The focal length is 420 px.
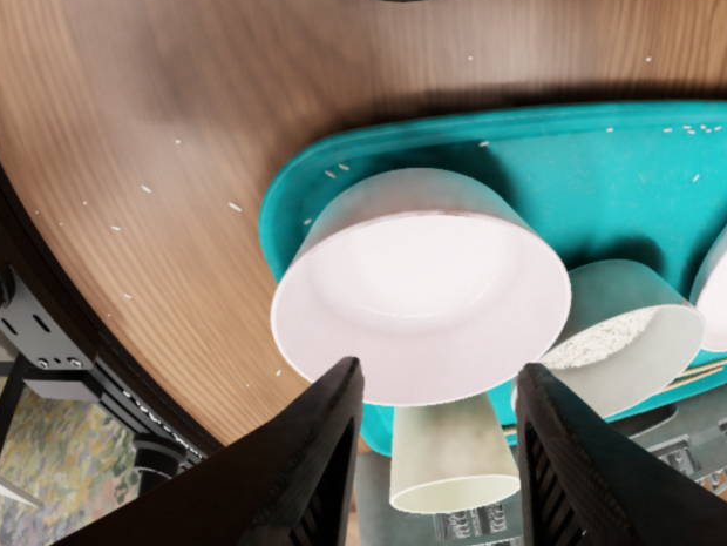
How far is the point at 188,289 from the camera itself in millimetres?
228

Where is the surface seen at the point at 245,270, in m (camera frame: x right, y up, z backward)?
(-0.062, 0.001, -0.217)

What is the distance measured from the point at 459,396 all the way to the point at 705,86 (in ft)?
0.638

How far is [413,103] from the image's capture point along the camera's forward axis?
153 mm

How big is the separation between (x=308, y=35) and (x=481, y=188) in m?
0.086

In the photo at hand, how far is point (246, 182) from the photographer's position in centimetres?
18.0

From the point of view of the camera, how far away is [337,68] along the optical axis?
0.144 metres

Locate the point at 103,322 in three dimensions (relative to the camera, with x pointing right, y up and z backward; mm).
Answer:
(-180, -35, -253)

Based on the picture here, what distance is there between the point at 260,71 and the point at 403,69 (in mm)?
55

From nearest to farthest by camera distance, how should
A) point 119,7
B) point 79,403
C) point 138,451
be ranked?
point 119,7 → point 138,451 → point 79,403

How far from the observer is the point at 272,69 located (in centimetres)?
14.5

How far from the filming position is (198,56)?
140 mm

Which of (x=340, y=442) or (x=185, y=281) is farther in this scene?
(x=185, y=281)

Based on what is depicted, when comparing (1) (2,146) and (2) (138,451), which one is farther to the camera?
(2) (138,451)

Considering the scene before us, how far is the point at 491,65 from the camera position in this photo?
140 millimetres

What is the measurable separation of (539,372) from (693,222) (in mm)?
179

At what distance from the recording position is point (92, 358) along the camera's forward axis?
229 mm
